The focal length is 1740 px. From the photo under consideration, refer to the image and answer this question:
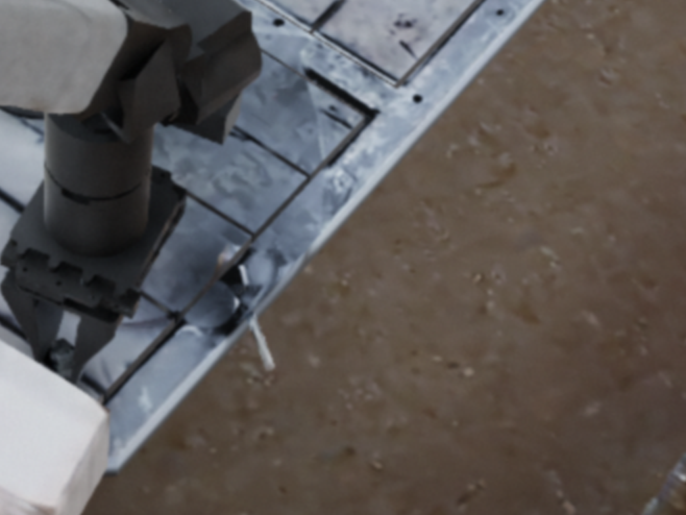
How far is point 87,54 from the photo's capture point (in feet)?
2.55

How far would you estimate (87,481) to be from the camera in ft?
3.15

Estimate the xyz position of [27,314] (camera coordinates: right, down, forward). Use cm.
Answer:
(-17.7, 3.2, 97.1)

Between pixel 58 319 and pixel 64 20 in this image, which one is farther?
pixel 58 319

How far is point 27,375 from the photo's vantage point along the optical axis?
3.066 feet

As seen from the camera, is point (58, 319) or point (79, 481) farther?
point (58, 319)

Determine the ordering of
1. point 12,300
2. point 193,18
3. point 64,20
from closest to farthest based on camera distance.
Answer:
point 64,20
point 193,18
point 12,300

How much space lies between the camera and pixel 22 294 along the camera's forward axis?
956 millimetres

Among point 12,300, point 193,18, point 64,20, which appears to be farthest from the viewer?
point 12,300

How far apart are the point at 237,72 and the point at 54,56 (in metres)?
0.17

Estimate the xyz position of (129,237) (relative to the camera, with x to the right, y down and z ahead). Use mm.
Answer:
(-116, -11, 945)

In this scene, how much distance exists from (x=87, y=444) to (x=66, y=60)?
248mm

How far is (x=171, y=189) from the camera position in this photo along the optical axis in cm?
98.0

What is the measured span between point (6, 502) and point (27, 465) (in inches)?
0.91

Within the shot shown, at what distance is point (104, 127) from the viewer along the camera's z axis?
2.835 ft

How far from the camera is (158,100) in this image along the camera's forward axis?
0.84 m

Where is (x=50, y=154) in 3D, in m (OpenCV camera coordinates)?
(-0.150, -0.053, 0.891)

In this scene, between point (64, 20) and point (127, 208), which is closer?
point (64, 20)

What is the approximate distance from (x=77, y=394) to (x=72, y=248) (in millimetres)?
79

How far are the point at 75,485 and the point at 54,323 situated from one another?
0.373 feet

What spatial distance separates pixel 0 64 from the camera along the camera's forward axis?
74.1 cm

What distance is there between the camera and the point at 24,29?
0.74 meters

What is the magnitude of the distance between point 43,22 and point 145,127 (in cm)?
11.5
